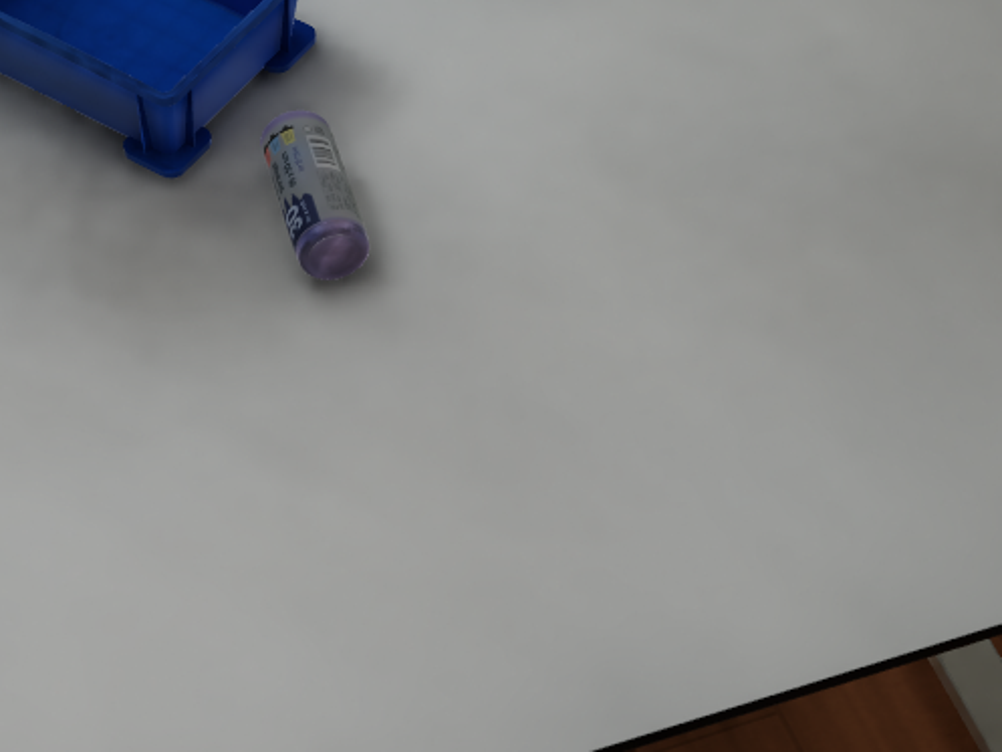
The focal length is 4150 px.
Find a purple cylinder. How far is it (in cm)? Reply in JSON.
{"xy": [305, 142], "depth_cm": 266.6}
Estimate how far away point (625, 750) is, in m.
2.416
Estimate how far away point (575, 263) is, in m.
2.654
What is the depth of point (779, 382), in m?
2.581
